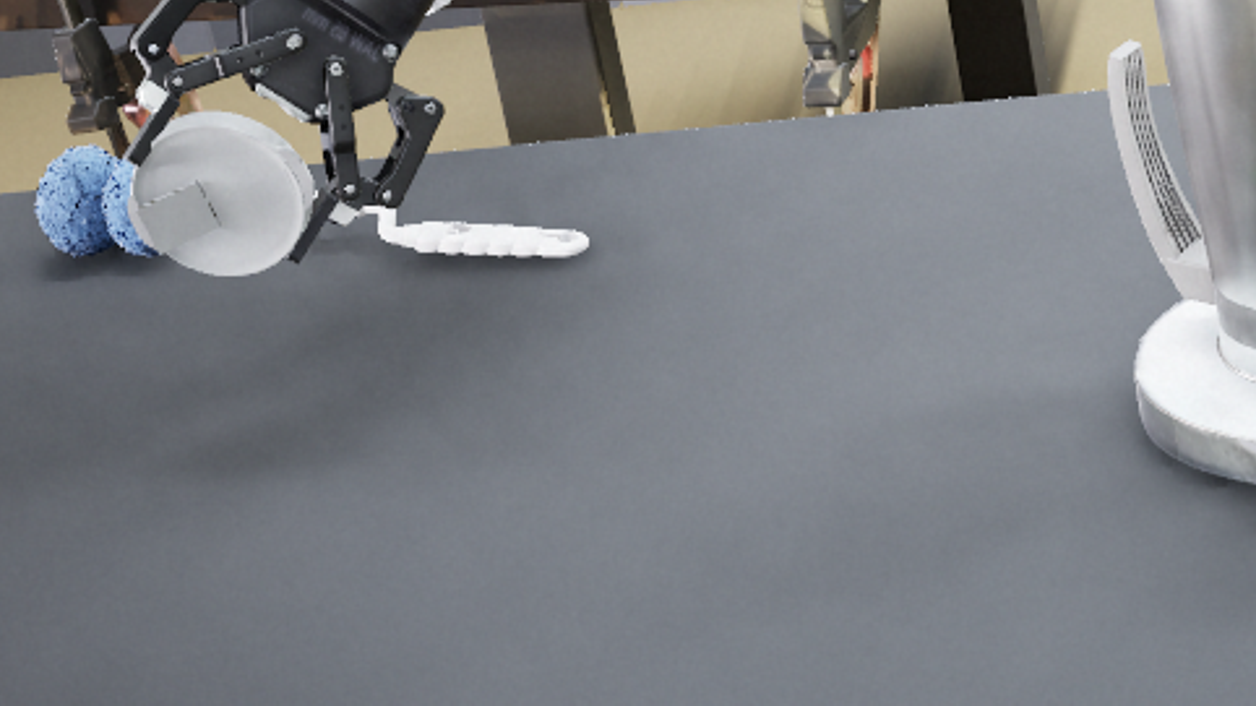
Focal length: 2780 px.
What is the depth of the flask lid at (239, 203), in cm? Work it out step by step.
True span ≈ 8.3 cm
Edge pixels: (146, 157), (302, 235)
Span in pixels = √((302 - 146)² + (235 - 157)²) = 174 px
Distance from the camera = focal length × true span / span in pixels = 2780 × 8.3 / 174 = 132.6 cm
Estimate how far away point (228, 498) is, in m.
1.30
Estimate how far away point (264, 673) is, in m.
1.16
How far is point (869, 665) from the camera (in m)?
1.09
